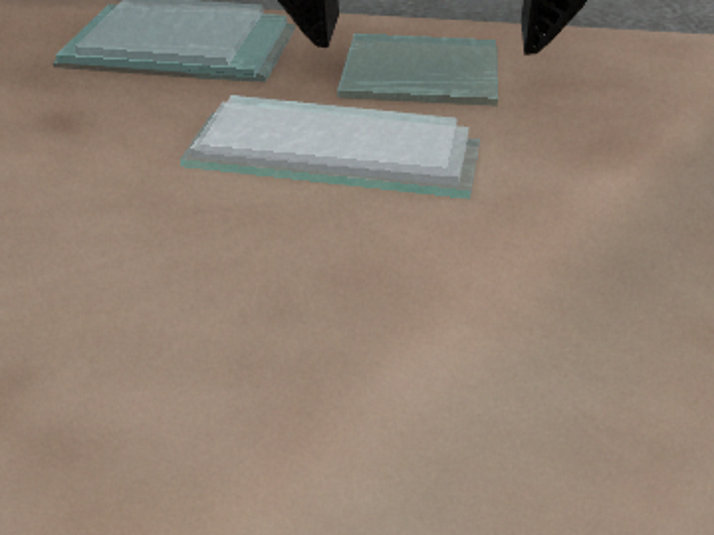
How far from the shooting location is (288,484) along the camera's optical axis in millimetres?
149

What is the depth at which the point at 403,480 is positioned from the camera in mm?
148

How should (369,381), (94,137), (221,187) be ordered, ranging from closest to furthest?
(369,381) → (221,187) → (94,137)

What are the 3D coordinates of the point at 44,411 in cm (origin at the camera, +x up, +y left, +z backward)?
(-3.0, 6.5, -16.4)

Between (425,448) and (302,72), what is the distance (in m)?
0.162

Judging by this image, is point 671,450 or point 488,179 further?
point 488,179

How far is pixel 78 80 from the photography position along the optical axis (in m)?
0.271

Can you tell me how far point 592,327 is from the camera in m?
0.177

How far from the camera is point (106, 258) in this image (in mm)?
199

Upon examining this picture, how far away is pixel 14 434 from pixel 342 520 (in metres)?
0.069

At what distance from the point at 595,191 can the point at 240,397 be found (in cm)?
11.7

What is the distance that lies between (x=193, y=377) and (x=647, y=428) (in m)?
0.096

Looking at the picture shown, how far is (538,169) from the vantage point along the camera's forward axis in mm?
225

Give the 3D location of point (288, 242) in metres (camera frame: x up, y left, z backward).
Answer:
(0.007, 0.018, -0.202)

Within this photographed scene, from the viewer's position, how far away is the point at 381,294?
0.187 m

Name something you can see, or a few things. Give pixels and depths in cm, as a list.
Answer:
- rectangular glass tile [233,167]: 22.5 cm
- glass pane [429,60]: 27.1 cm

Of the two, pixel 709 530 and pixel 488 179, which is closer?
pixel 709 530

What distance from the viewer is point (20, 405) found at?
16.5 cm
